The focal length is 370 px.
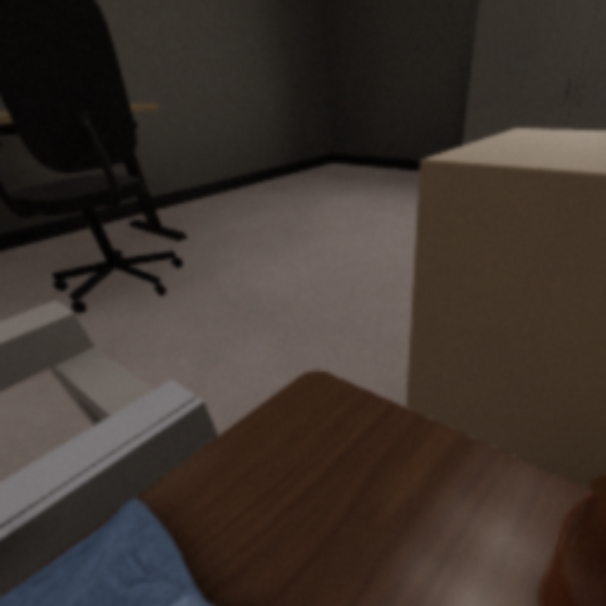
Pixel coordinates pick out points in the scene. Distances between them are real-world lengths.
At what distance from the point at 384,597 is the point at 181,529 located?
0.11m

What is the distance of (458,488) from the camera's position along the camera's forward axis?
168mm

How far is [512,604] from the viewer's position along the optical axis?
0.11 metres

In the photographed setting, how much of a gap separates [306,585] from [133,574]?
0.08 m

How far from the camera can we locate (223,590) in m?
0.14

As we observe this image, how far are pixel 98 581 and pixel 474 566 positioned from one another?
16.7 cm

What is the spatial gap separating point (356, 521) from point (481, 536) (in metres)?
0.06

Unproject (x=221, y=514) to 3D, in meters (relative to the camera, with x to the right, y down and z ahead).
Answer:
(-0.041, 0.122, 0.180)

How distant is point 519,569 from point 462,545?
0.03m

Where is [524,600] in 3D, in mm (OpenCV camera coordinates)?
(95, 131, 113)

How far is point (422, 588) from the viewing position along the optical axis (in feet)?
0.41

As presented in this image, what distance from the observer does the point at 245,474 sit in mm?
202

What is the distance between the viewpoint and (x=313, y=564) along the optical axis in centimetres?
14.6

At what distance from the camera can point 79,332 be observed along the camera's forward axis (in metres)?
0.40

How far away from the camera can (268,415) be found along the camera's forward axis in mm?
246

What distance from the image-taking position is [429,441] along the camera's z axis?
20.1 cm

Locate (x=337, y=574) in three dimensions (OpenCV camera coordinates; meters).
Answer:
(0.017, 0.131, 0.139)
